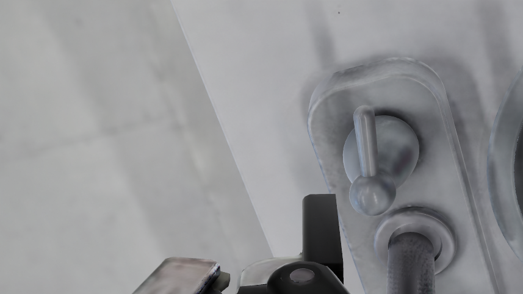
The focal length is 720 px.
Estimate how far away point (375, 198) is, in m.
0.250
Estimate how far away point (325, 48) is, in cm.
29.9
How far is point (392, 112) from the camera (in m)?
0.288
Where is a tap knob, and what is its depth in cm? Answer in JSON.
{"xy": [388, 160], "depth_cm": 26.5}
